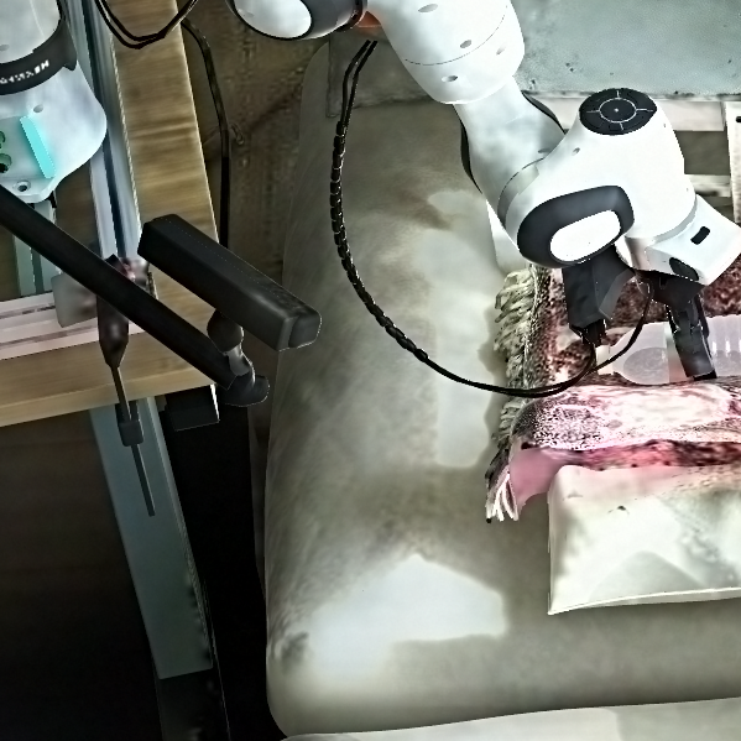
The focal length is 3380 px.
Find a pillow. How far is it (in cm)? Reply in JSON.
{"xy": [689, 509], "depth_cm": 311.9}
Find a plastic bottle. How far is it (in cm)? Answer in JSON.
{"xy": [735, 343], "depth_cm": 329.7}
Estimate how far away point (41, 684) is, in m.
3.81
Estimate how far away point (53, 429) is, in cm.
408.2
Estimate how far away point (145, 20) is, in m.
3.37
